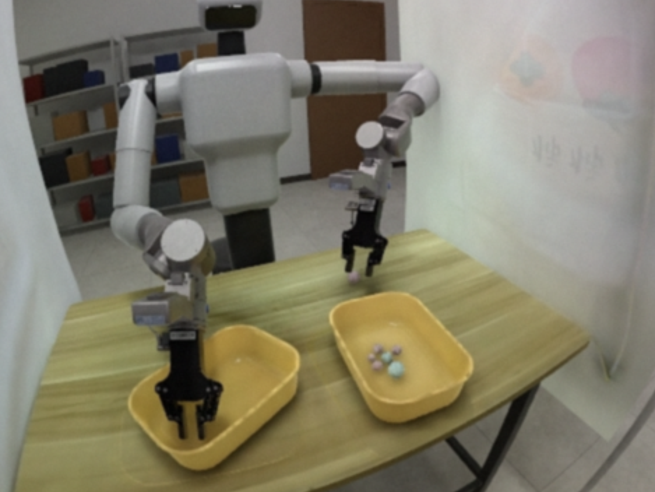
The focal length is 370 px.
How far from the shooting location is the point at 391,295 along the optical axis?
26.01 inches

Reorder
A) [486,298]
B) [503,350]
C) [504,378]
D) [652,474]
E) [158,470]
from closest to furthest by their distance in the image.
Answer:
[158,470]
[504,378]
[503,350]
[486,298]
[652,474]

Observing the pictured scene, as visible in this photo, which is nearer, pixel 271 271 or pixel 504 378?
pixel 504 378

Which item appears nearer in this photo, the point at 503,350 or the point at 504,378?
the point at 504,378

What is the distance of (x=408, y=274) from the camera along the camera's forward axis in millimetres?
839

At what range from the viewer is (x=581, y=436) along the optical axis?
3.423ft

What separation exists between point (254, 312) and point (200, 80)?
1.666 ft

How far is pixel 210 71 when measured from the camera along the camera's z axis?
0.707m

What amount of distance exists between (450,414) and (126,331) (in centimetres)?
62.8

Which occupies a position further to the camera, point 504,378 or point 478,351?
point 478,351

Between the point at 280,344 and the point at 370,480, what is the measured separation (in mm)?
838

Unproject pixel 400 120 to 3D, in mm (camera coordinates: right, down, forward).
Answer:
(151, -259, 722)

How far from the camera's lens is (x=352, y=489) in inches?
40.51

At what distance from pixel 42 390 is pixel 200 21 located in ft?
2.699

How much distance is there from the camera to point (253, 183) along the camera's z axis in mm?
869

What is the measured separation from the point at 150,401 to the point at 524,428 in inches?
51.34

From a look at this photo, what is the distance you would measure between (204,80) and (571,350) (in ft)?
3.000

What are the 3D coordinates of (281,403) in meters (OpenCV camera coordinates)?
(-0.067, 0.227, 0.496)

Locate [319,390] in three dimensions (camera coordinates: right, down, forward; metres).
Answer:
(-0.014, 0.225, 0.542)

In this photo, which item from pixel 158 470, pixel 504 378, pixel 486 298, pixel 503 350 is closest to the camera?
pixel 158 470

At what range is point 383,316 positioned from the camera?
67.3 cm

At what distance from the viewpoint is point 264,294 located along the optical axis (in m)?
0.796

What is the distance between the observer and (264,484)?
39.4 centimetres
